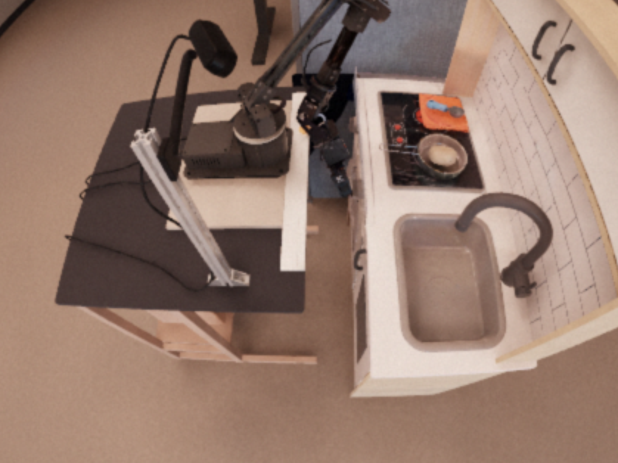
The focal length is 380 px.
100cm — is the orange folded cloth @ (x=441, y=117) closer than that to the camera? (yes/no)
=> yes
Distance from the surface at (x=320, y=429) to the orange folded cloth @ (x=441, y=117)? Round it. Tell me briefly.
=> Straight line: 94cm.
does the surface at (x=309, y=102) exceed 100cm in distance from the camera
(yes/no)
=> no
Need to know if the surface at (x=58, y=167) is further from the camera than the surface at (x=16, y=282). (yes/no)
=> yes
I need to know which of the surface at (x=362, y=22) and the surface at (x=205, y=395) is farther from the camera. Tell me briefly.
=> The more distant is the surface at (x=205, y=395).
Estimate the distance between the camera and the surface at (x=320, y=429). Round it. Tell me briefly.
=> It's roughly 103cm from the lens.
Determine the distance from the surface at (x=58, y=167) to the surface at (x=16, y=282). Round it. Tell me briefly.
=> Somewhere around 63cm.
